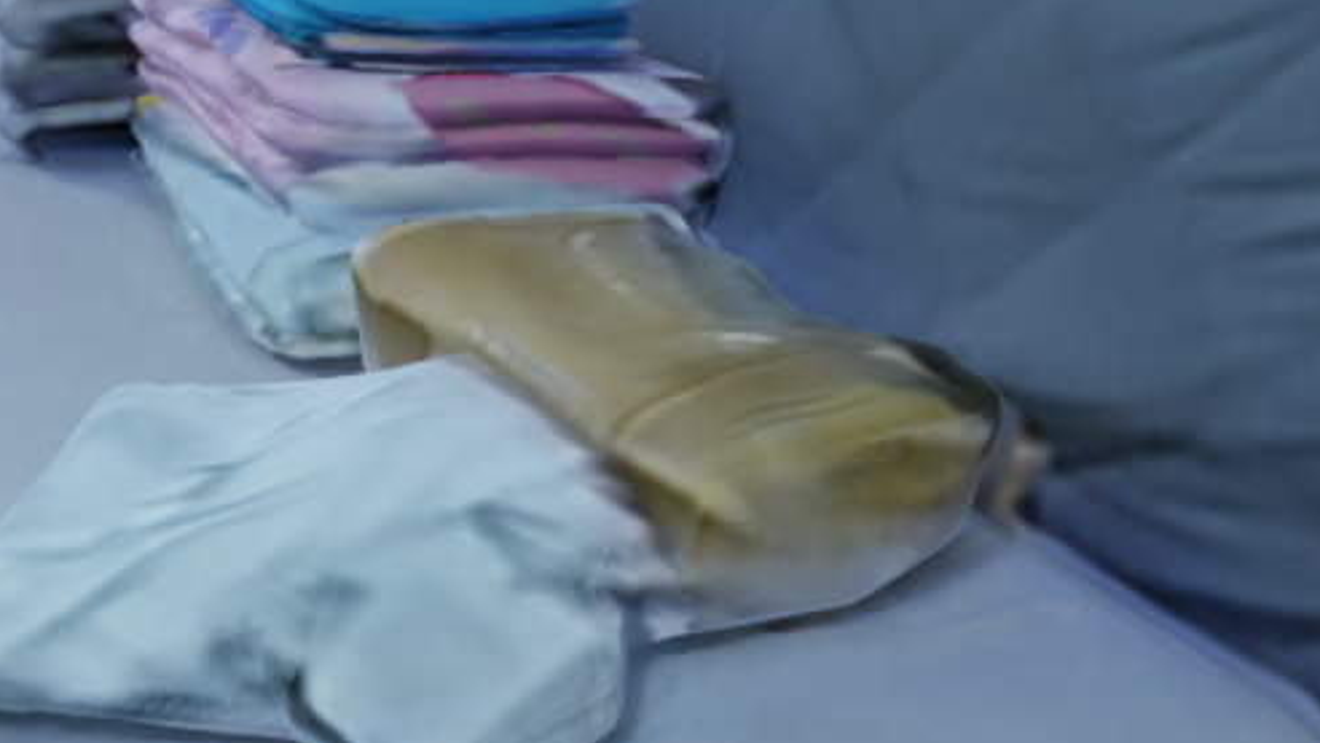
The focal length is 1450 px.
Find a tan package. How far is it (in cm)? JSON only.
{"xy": [822, 478], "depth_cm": 62.9}
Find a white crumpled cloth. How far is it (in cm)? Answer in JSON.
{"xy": [500, 588], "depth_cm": 57.2}
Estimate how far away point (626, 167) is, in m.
0.995
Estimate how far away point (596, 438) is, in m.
0.658
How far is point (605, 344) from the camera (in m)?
0.728
